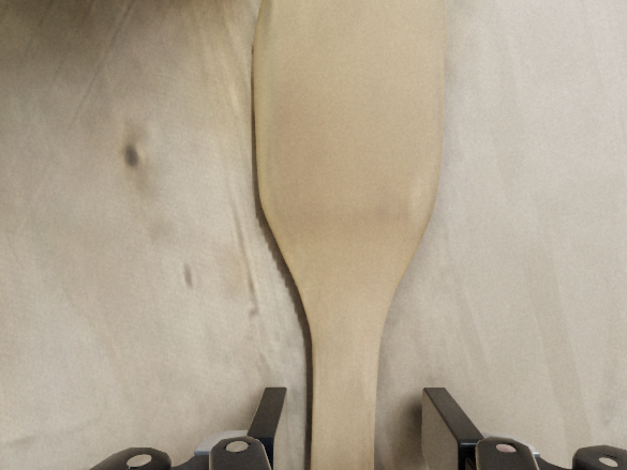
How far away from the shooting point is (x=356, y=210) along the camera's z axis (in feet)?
0.451

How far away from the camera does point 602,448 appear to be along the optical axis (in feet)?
0.292

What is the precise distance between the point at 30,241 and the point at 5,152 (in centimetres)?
3.1

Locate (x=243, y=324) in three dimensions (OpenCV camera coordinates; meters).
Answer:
(-0.023, 0.030, 0.144)

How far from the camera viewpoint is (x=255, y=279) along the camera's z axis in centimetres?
14.4

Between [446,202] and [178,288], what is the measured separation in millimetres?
95

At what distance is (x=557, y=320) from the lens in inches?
5.58

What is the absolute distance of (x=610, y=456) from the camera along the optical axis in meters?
0.086

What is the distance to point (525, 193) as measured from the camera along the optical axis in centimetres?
14.2

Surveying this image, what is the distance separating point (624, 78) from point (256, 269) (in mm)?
140

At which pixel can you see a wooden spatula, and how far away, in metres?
(357, 99), 0.139 metres

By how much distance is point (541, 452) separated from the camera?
0.141 metres

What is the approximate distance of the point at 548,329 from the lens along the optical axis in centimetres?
14.2

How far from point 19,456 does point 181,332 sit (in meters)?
0.069

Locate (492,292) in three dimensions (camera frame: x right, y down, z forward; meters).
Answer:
(0.060, 0.020, 0.142)
